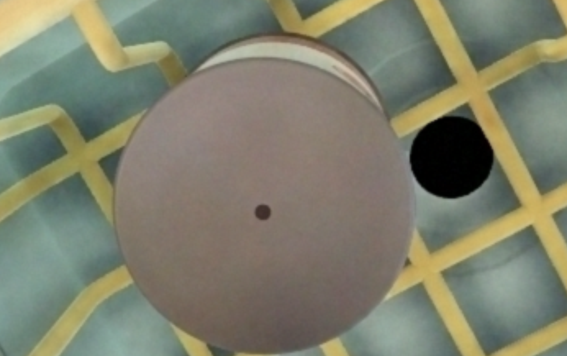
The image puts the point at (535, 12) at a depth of 0.241 metres.
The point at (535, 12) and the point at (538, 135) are 0.025 metres apart.
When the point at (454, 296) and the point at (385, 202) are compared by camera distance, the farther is the point at (454, 296).
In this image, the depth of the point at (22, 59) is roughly 0.216 metres.
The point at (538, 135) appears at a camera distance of 0.246 metres.
